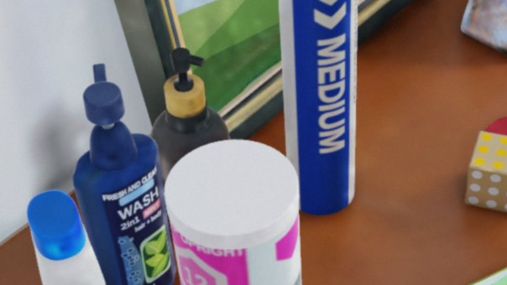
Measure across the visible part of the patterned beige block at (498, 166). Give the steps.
Actual size ≈ 7.5 cm
Endpoints: (490, 208), (505, 135)
Size in the image = √((505 − 490)² + (208 − 135)²) = 75 px
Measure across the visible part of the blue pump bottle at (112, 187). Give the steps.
Actual size ≈ 7.8 cm
Endpoints: (75, 193), (161, 181)
Size in the image = √((161 − 75)² + (193 − 181)²) = 87 px
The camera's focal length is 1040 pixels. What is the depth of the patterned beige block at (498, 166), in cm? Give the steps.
Distance = focal length × actual size ÷ size in the image = 1040 × 7.5 ÷ 75 = 104.0 cm
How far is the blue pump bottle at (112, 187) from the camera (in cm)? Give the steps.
Distance = focal length × actual size ÷ size in the image = 1040 × 7.8 ÷ 87 = 93.2 cm
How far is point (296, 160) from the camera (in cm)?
100.9
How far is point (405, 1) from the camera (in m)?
1.26
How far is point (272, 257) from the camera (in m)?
0.53
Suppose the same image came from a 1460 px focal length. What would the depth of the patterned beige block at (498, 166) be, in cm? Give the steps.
Distance = focal length × actual size ÷ size in the image = 1460 × 7.5 ÷ 75 = 146.0 cm
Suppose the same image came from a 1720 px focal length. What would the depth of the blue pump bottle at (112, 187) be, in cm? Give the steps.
Distance = focal length × actual size ÷ size in the image = 1720 × 7.8 ÷ 87 = 154.2 cm
